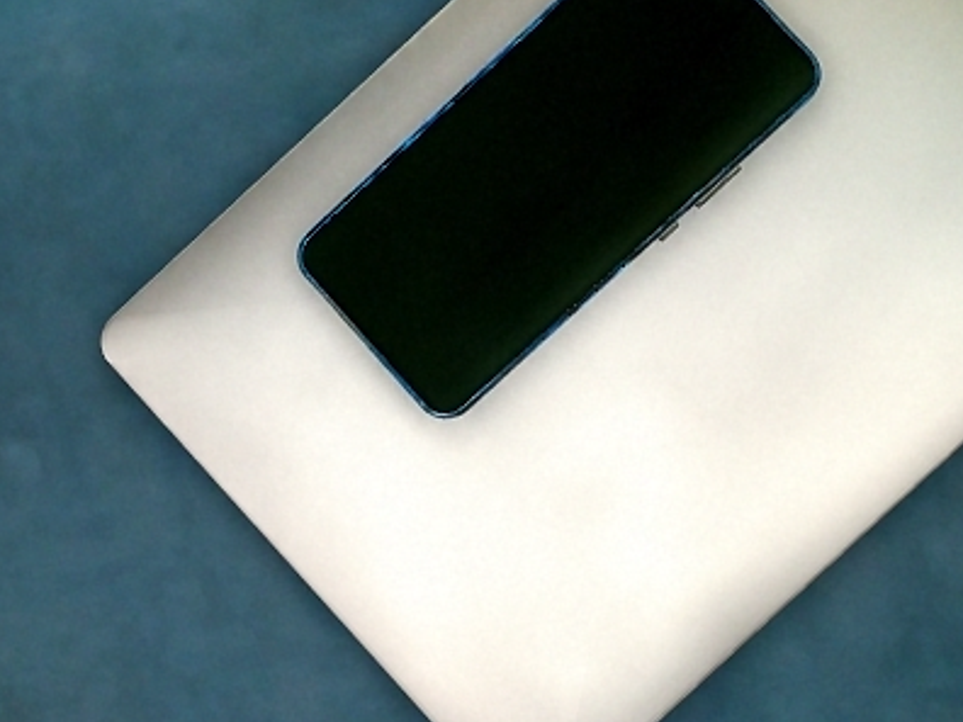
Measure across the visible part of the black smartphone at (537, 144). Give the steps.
Real size ≈ 7.5 cm
Opposite edges: (474, 77), (640, 255)
Size in the image = √((640 - 474)² + (255 - 77)²) = 243 px
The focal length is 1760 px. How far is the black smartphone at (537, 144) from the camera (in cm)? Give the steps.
Depth = focal length · real size / size in the image = 1760 · 7.5 / 243 = 54.3 cm
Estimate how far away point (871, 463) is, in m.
0.55
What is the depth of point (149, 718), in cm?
57.6
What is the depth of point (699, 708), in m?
0.56
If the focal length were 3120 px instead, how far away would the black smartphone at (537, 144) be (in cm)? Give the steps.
Depth = focal length · real size / size in the image = 3120 · 7.5 / 243 = 96.3 cm
